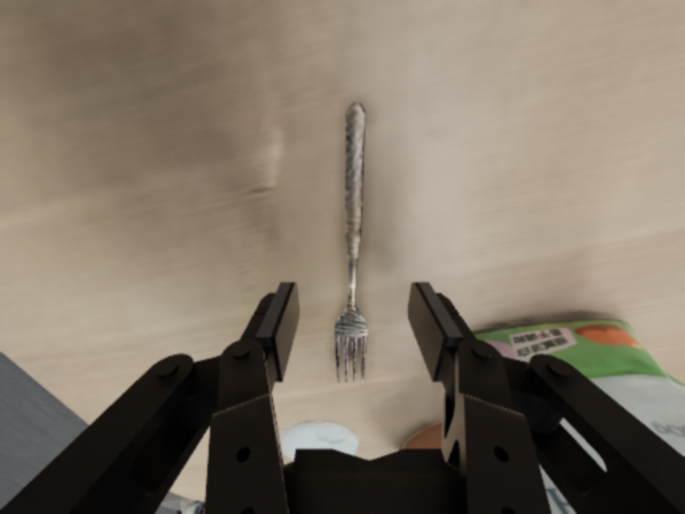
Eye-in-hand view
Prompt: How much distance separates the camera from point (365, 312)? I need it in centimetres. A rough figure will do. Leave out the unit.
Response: 16

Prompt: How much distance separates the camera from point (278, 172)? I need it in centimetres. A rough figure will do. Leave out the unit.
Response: 12

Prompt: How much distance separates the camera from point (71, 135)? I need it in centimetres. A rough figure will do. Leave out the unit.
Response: 11

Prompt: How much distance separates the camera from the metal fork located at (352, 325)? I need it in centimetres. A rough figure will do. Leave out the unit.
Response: 16

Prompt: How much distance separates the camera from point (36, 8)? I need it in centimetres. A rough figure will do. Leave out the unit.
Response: 9

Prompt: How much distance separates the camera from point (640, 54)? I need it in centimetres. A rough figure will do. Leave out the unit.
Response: 10

